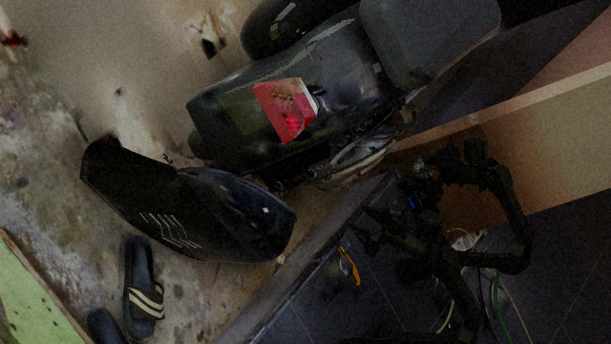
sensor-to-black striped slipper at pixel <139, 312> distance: 13.5 feet
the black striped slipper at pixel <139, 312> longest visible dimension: 0.9 feet
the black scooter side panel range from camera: 13.7 feet
